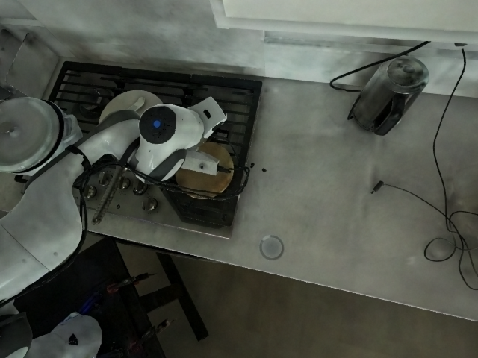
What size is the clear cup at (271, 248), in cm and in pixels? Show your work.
Real size ≈ 7.1 cm
Edge pixels: (271, 234), (271, 260)
Size in pixels = 260 - 234 = 26 px
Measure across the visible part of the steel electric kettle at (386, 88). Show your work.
Real size ≈ 12.3 cm
Edge pixels: (371, 78), (410, 106)
Size in pixels = √((410 - 371)² + (106 - 78)²) = 48 px
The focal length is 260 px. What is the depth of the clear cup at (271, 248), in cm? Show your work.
Depth = focal length × real size / size in pixels = 260 × 7.1 / 26 = 71.0 cm
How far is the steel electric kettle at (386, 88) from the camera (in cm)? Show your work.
Depth = focal length × real size / size in pixels = 260 × 12.3 / 48 = 66.6 cm
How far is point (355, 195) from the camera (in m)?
0.754
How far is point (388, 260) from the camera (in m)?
0.699
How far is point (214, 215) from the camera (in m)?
0.813
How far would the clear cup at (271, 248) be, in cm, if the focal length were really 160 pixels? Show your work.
Depth = focal length × real size / size in pixels = 160 × 7.1 / 26 = 43.7 cm
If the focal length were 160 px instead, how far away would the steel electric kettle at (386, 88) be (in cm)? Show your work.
Depth = focal length × real size / size in pixels = 160 × 12.3 / 48 = 41.0 cm
